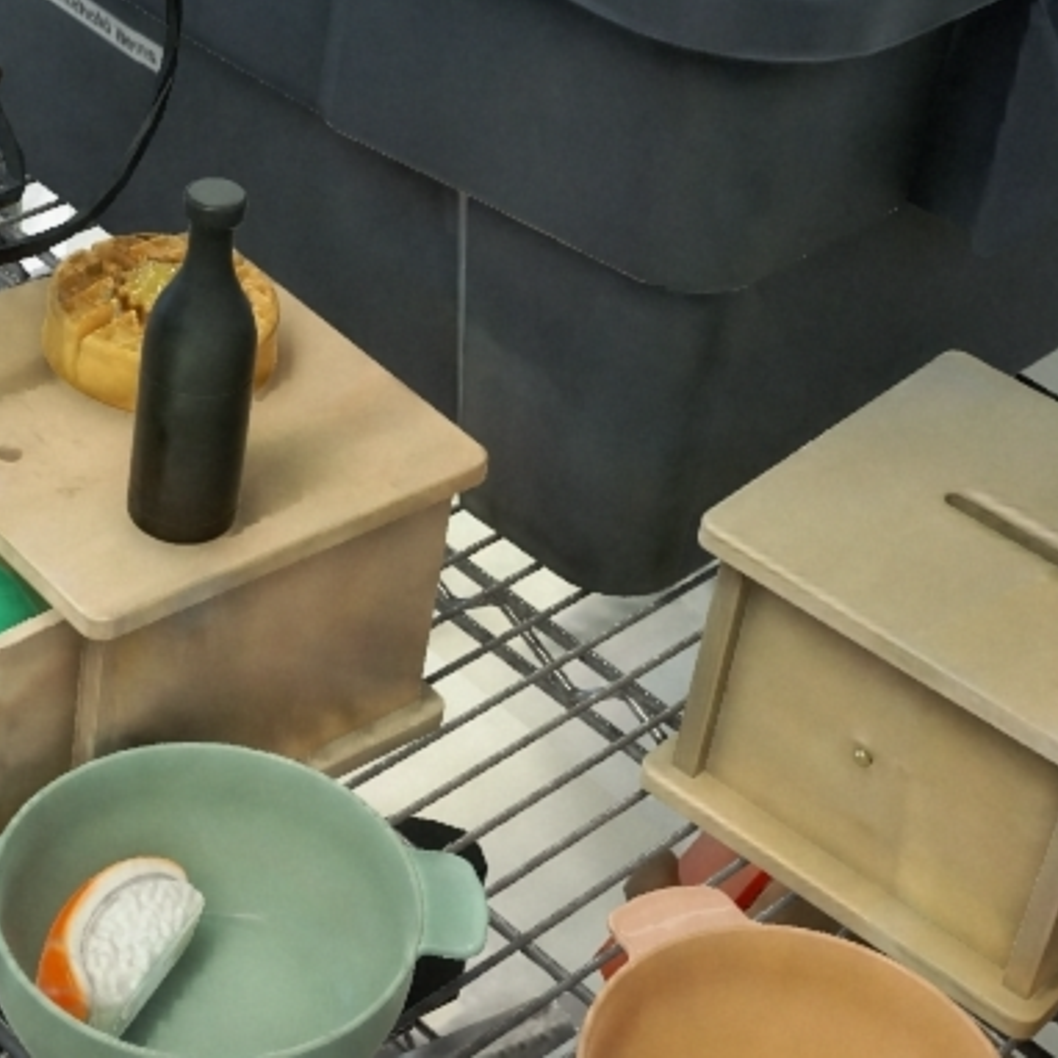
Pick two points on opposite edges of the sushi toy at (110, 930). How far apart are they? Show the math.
Real size ~ 3.5 cm
Edge pixels: (70, 900), (166, 971)
Apparent size = sqrt((166 - 70)**2 + (971 - 900)**2) = 119 px
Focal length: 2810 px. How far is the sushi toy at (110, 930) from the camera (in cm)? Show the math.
Distance = focal length * real size / apparent size = 2810 * 3.5 / 119 = 82.6 cm
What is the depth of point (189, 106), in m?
1.019
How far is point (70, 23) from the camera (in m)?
1.054
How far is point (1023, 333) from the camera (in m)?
1.097
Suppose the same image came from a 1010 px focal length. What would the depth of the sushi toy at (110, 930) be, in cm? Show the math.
Distance = focal length * real size / apparent size = 1010 * 3.5 / 119 = 29.7 cm
